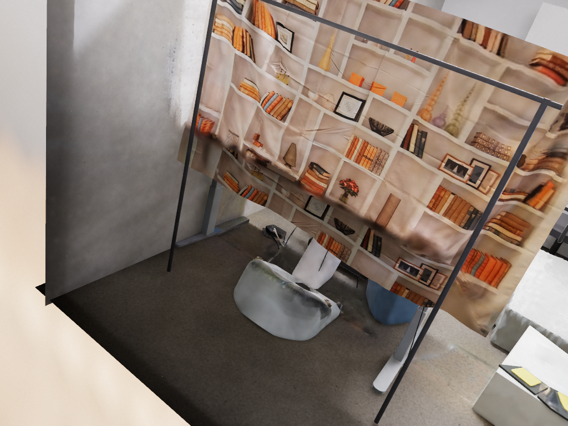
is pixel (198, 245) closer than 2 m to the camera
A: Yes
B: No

B

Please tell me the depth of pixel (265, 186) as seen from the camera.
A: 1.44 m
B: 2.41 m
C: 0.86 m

B

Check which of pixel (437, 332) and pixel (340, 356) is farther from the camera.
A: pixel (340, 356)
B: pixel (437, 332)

B

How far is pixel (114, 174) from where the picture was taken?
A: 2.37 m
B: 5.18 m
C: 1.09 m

A

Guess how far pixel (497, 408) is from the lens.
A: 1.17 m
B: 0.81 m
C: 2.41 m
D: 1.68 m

C

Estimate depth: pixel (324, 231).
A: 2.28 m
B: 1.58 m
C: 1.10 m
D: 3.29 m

A

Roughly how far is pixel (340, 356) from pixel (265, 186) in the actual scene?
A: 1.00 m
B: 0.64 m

A

